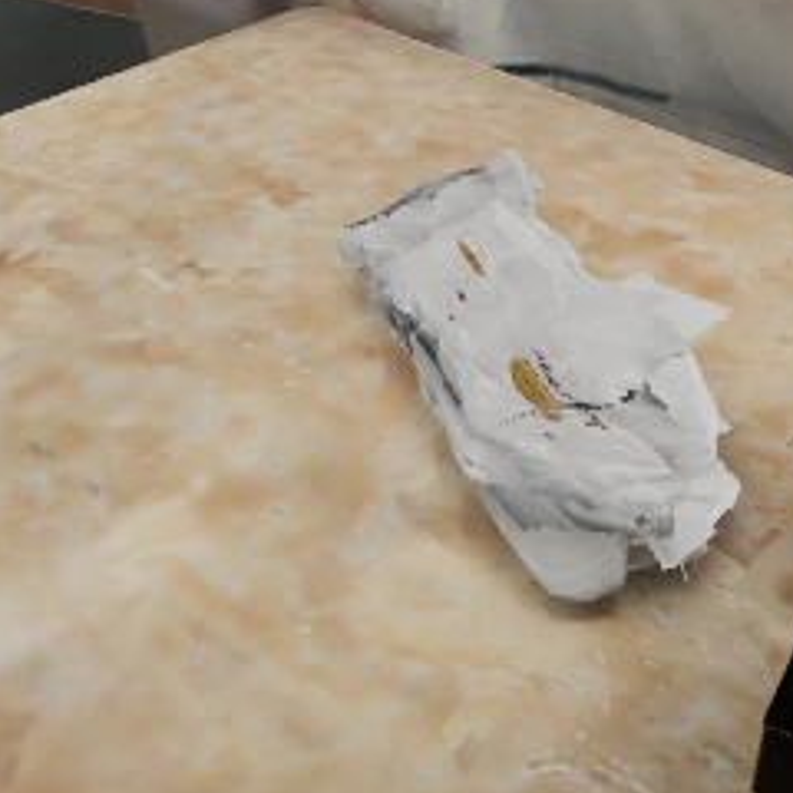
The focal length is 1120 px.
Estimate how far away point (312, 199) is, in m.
0.794
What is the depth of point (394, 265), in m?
0.672
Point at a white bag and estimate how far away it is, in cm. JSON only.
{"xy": [563, 470], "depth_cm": 52.5}
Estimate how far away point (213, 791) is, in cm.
44.4
